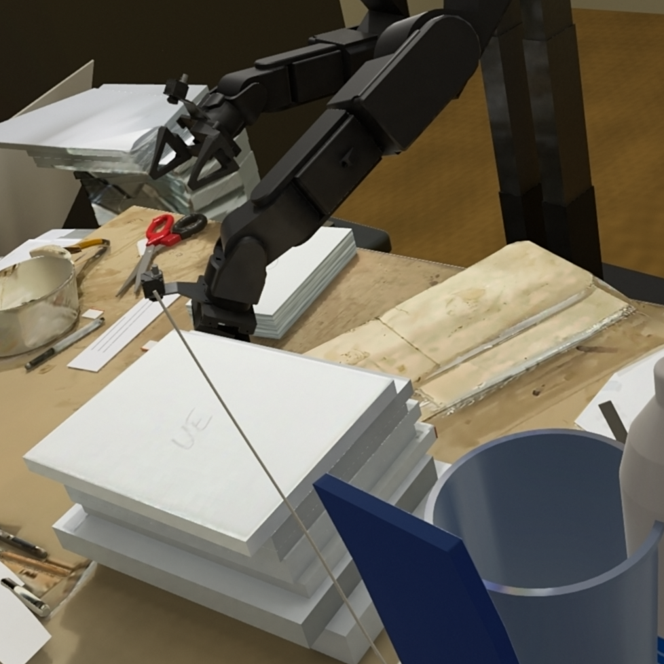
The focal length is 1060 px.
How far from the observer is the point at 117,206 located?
2.021 meters

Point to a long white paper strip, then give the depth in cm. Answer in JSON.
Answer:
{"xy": [138, 322], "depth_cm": 145.2}

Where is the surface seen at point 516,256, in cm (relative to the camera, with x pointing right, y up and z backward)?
(23.7, 9.7, -136.3)

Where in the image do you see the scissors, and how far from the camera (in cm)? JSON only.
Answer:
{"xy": [168, 240], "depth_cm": 162.1}

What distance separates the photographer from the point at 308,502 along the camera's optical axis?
86.0cm

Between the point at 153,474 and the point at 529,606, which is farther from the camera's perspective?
the point at 153,474

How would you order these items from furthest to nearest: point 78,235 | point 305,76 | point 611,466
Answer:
point 78,235, point 305,76, point 611,466

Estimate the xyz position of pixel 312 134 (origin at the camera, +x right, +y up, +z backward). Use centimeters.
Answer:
(-2.2, 22.8, -122.1)

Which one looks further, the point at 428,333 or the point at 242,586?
the point at 428,333

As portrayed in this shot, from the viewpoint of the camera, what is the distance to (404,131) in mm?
1204

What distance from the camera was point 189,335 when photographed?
1.073 metres

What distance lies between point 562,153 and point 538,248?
0.419m

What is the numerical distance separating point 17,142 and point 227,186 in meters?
0.420

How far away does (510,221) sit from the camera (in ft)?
6.181

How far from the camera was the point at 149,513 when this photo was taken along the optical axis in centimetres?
87.1

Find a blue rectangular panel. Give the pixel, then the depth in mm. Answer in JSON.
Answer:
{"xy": [398, 546], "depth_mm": 580}

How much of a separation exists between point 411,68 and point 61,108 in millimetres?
1199

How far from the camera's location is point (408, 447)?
0.969 meters

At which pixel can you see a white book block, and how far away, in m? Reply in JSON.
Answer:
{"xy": [137, 563], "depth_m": 0.959}

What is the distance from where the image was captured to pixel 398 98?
3.926ft

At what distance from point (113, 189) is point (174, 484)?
4.020 feet
